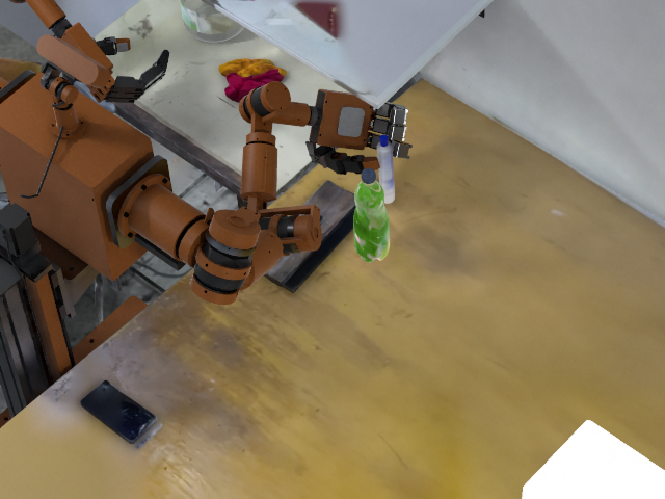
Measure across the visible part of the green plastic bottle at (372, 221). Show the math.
Real size ≈ 7.4 cm
Endpoints: (353, 221), (388, 221)
Apparent size = 388 - 353 = 35 px
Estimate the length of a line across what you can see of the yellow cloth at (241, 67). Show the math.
Real size ≈ 13.7 cm
Endpoints: (218, 67), (277, 67)
Apparent size = 277 - 218 = 59 px
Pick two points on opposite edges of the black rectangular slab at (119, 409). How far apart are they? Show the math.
Real size ≈ 8.0 cm
Endpoints: (107, 427), (129, 397)
Apparent size = sqrt((129 - 107)^2 + (427 - 397)^2) = 37 px
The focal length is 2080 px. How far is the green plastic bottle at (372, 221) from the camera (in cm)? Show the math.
Depth = focal length * real size / apparent size = 2080 * 7.4 / 35 = 439.8 cm
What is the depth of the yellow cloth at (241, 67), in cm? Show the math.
Depth = focal length * real size / apparent size = 2080 * 13.7 / 59 = 483.0 cm
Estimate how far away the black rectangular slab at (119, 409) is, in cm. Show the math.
Depth = focal length * real size / apparent size = 2080 * 8.0 / 37 = 449.7 cm
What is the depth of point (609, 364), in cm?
425.7
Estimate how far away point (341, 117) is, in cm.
446.9
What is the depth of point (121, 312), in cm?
510.0
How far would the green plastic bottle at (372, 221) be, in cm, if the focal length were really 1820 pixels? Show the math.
Depth = focal length * real size / apparent size = 1820 * 7.4 / 35 = 384.8 cm
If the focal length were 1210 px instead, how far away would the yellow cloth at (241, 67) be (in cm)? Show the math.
Depth = focal length * real size / apparent size = 1210 * 13.7 / 59 = 281.0 cm
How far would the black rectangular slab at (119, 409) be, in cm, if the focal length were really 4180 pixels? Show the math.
Depth = focal length * real size / apparent size = 4180 * 8.0 / 37 = 903.8 cm
